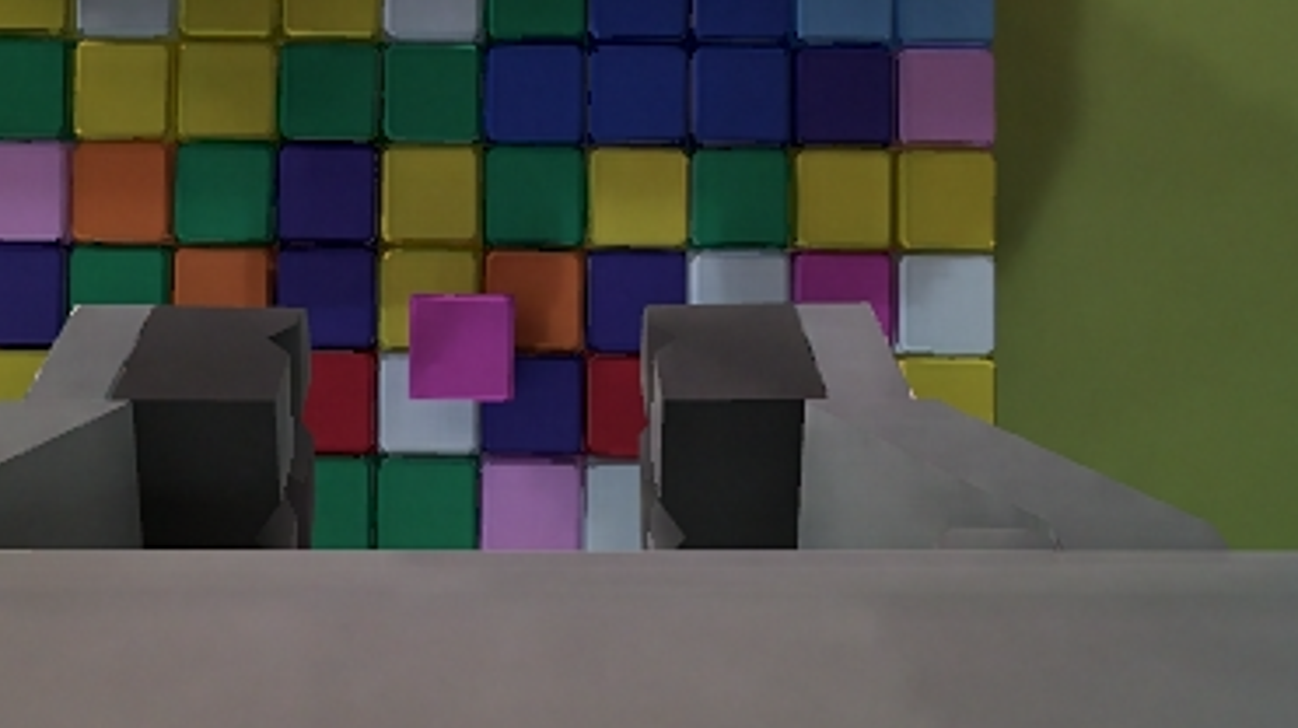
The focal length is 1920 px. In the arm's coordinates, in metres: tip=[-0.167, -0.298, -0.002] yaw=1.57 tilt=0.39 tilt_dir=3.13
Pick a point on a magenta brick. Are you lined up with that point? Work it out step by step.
Magenta brick: pixel (449, 344)
Where the gripper would land: (478, 390)
Offset right in the image ≈ -0.002 m
Offset up in the image ≈ 0.003 m
Image right, in the arm's axes = (cos(yaw), sin(yaw)) = (cos(1.57), sin(1.57)) = (0.001, 1.000)
Image up, in the arm's axes = (-sin(yaw), cos(yaw)) = (-1.000, 0.001)
Move = offset right × image right + offset up × image up = -0.002 × (0.001, 1.000) + 0.003 × (-1.000, 0.001) = (-0.003, -0.002) m
New position = tip + move = (-0.167, -0.298) + (-0.003, -0.002) = (-0.170, -0.300) m
Length of the move = √((-0.003)² + (-0.002)²) = 0.004 m
Lined up (within 0.02 m)? 0.004 < 0.02, so yes
